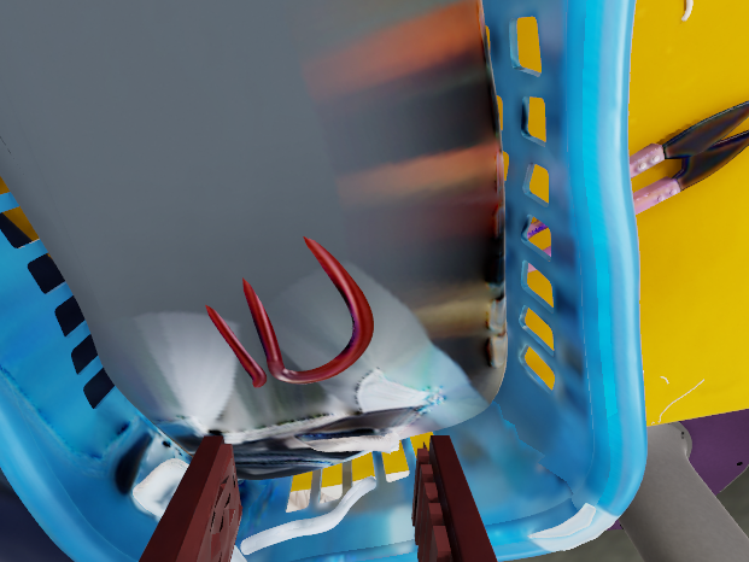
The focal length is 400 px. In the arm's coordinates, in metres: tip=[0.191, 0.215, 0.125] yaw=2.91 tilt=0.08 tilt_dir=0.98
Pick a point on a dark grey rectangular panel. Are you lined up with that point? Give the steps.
Dark grey rectangular panel: at (203, 193)
Where the gripper would land: (342, 304)
Gap right in the picture ~ -0.045 m
Gap up in the picture ~ 0.042 m
Picture right, in the arm's axes = (cos(yaw), sin(yaw)) = (cos(2.91), sin(2.91)) = (-0.973, 0.230)
Picture up, in the arm's axes = (-sin(yaw), cos(yaw)) = (-0.230, -0.973)
Move = gap right * picture right + gap up * picture up = -0.045 * (-0.973, 0.230) + 0.042 * (-0.230, -0.973) = (0.034, -0.051) m
New position = tip + move = (0.191, 0.215) + (0.034, -0.051) = (0.225, 0.164) m
Distance to move = sqrt(0.034**2 + (-0.051)**2) = 0.061 m
Lined up (within 0.02 m)? 0.061 >= 0.02, so no
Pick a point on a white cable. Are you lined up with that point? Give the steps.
White cable: at (328, 521)
Where the gripper would land: (342, 304)
Gap right in the picture ~ -0.004 m
Gap up in the picture ~ -0.073 m
Picture right, in the arm's axes = (cos(yaw), sin(yaw)) = (cos(2.91), sin(2.91)) = (-0.973, 0.230)
Picture up, in the arm's axes = (-sin(yaw), cos(yaw)) = (-0.230, -0.973)
Move = gap right * picture right + gap up * picture up = -0.004 * (-0.973, 0.230) + (-0.073) * (-0.230, -0.973) = (0.021, 0.070) m
New position = tip + move = (0.191, 0.215) + (0.021, 0.070) = (0.212, 0.285) m
Distance to move = sqrt(0.021**2 + 0.070**2) = 0.073 m
Lined up (within 0.02 m)? 0.073 >= 0.02, so no
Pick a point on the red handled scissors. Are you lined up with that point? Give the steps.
Red handled scissors: at (362, 320)
Where the gripper would land: (342, 304)
Gap right in the picture ~ 0.007 m
Gap up in the picture ~ -0.005 m
Picture right, in the arm's axes = (cos(yaw), sin(yaw)) = (cos(2.91), sin(2.91)) = (-0.973, 0.230)
Picture up, in the arm's axes = (-sin(yaw), cos(yaw)) = (-0.230, -0.973)
Move = gap right * picture right + gap up * picture up = 0.007 * (-0.973, 0.230) + (-0.005) * (-0.230, -0.973) = (-0.006, 0.006) m
New position = tip + move = (0.191, 0.215) + (-0.006, 0.006) = (0.185, 0.221) m
Distance to move = sqrt((-0.006)**2 + 0.006**2) = 0.008 m
Lined up (within 0.02 m)? 0.008 < 0.02, so yes
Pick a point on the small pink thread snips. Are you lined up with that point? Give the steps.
Small pink thread snips: at (707, 147)
Where the gripper would land: (342, 304)
Gap right in the picture ~ 0.148 m
Gap up in the picture ~ 0.050 m
Picture right, in the arm's axes = (cos(yaw), sin(yaw)) = (cos(2.91), sin(2.91)) = (-0.973, 0.230)
Picture up, in the arm's axes = (-sin(yaw), cos(yaw)) = (-0.230, -0.973)
Move = gap right * picture right + gap up * picture up = 0.148 * (-0.973, 0.230) + 0.050 * (-0.230, -0.973) = (-0.156, -0.015) m
New position = tip + move = (0.191, 0.215) + (-0.156, -0.015) = (0.035, 0.200) m
Distance to move = sqrt((-0.156)**2 + (-0.015)**2) = 0.157 m
Lined up (within 0.02 m)? 0.157 >= 0.02, so no
